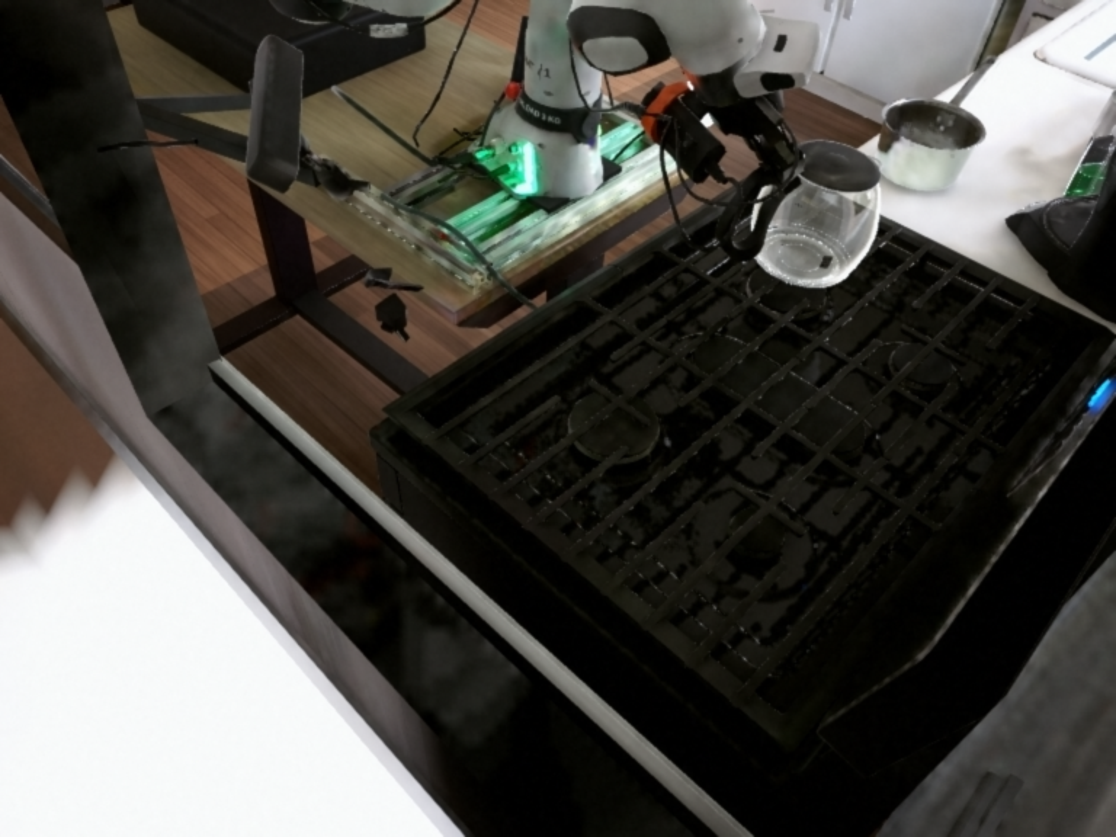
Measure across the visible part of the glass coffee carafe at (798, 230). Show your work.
True size ~ 14.6 cm
Edges: (751, 225), (873, 238)
Size in pixels = sqrt((873 - 751)**2 + (238 - 225)**2) = 123 px
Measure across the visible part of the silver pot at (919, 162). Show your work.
True size ~ 15.1 cm
Edges: (883, 108), (984, 128)
Size in pixels = sqrt((984 - 883)**2 + (128 - 108)**2) = 103 px
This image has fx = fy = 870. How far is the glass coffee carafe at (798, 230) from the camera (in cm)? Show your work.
Depth = focal length * true size / size in pixels = 870 * 14.6 / 123 = 103.3 cm
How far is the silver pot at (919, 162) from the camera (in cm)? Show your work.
Depth = focal length * true size / size in pixels = 870 * 15.1 / 103 = 127.5 cm
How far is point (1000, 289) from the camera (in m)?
1.156
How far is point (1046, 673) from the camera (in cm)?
103.9
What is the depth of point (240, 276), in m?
2.535
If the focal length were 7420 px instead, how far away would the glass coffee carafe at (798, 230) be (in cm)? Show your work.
Depth = focal length * true size / size in pixels = 7420 * 14.6 / 123 = 880.7 cm
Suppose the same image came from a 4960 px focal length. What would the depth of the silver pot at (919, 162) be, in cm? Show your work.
Depth = focal length * true size / size in pixels = 4960 * 15.1 / 103 = 727.1 cm
